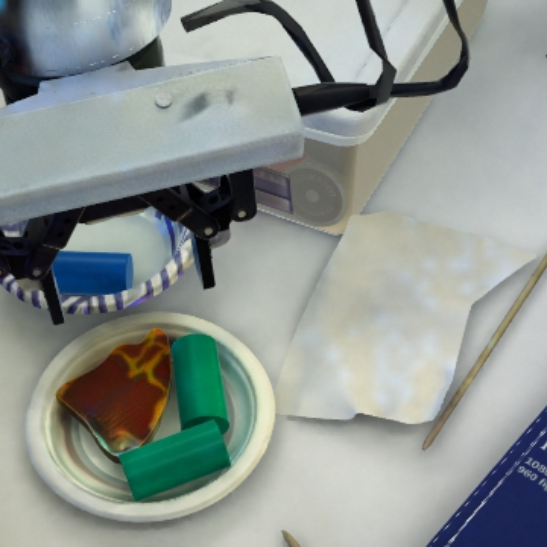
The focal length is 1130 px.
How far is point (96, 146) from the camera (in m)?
0.424
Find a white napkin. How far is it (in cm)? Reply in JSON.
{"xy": [368, 304], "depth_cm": 74.2}
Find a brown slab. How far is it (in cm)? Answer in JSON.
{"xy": [102, 406], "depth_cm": 69.3}
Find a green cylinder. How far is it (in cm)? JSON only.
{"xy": [177, 462], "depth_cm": 64.8}
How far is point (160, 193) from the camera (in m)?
0.541
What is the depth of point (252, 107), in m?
0.429
